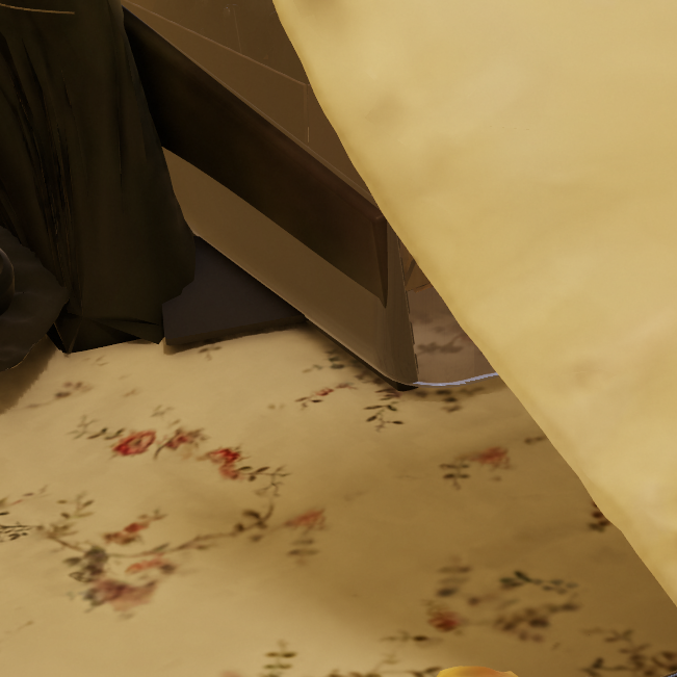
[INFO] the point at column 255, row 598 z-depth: 96.2 cm
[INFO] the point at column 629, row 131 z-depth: 80.0 cm
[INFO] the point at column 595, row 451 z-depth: 80.5 cm
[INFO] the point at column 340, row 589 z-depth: 96.6 cm
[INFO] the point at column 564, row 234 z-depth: 80.0 cm
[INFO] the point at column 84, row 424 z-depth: 112.9 cm
